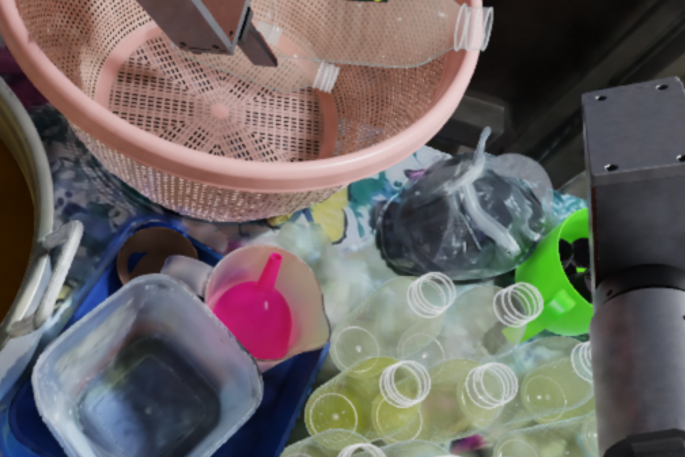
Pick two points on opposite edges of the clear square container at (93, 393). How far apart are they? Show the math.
Real span ≈ 14.7 cm
Edge pixels: (67, 456), (218, 319)
Span in the image = √((218 − 67)² + (456 − 319)²) = 204 px
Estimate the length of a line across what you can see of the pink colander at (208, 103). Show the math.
Real span ≈ 28.7 cm
Edge pixels: (13, 56), (413, 152)
Span in the image = √((413 − 13)² + (152 − 56)²) = 411 px
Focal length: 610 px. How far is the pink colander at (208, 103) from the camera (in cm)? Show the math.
Depth = focal length × real span ÷ span in the image = 610 × 28.7 ÷ 411 = 42.6 cm
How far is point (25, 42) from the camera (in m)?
0.412
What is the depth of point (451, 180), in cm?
62.0
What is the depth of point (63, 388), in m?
0.495
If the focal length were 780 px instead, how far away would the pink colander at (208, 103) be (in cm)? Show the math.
Depth = focal length × real span ÷ span in the image = 780 × 28.7 ÷ 411 = 54.5 cm
